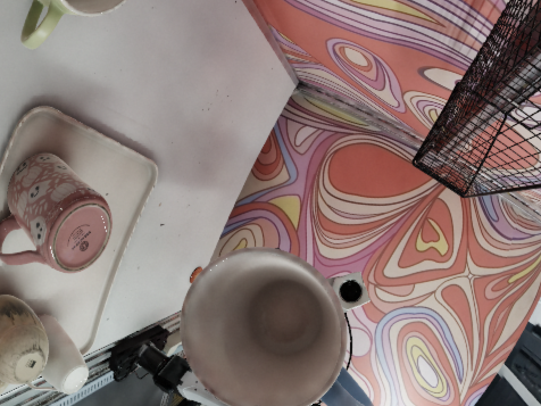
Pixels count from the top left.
Of point x=194, y=101 and the light blue mug located at x=290, y=322, the more distant from the viewpoint is point x=194, y=101.
The camera depth at the pink mug located at x=85, y=220 is 26.1 cm.
Of the pair point x=0, y=267 and point x=9, y=145, the one farther out is point x=0, y=267.
The distance from the camera to the beige rounded mug located at x=16, y=345 is 23.7 cm.
Comparing point x=61, y=297 and point x=83, y=49, the smaller distance from the camera belongs to point x=83, y=49.
The distance separating point x=233, y=137 and the light blue mug located at x=290, y=322 is roughly 51.4 cm.
The straight-line distance between the pink mug located at x=85, y=220 and the beige rounded mug located at x=16, y=345 is 17.7 cm.
Point x=66, y=98 is at a depth of 28.7 cm.
